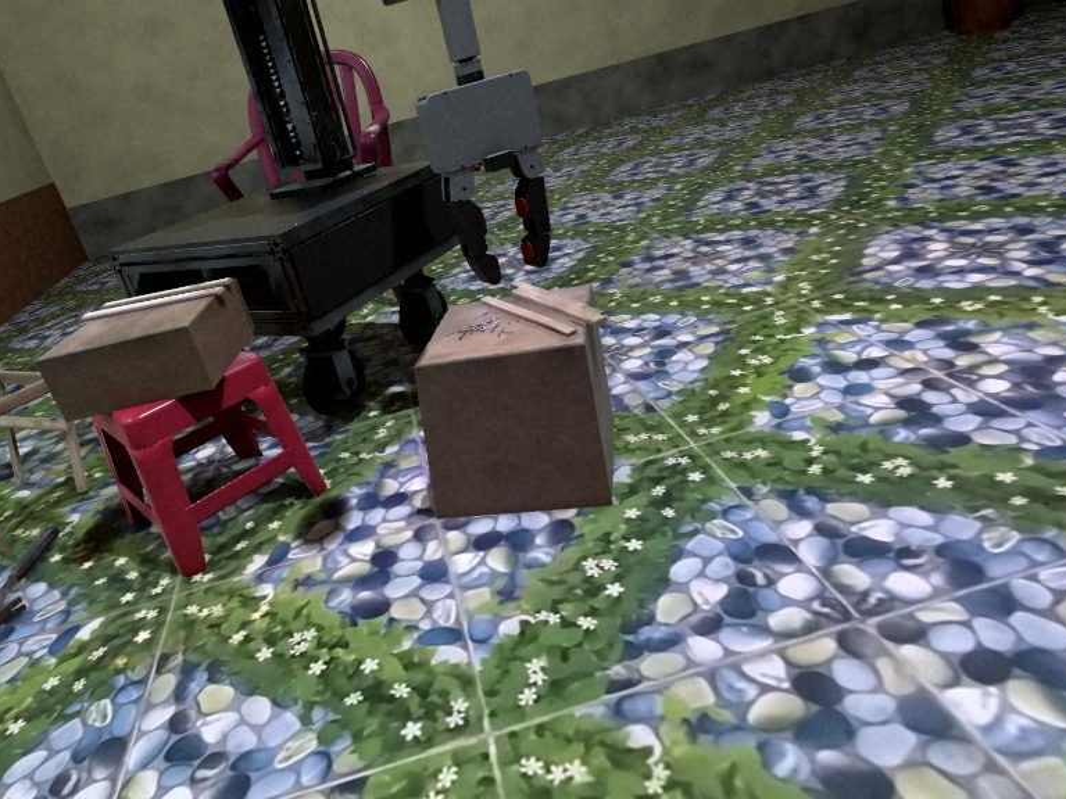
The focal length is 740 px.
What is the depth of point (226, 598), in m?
1.068
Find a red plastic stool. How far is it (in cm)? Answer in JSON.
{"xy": [132, 448], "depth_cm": 107.4}
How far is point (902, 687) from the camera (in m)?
0.698
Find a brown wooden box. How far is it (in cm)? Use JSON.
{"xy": [140, 354], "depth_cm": 105.8}
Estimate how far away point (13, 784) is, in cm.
84.5
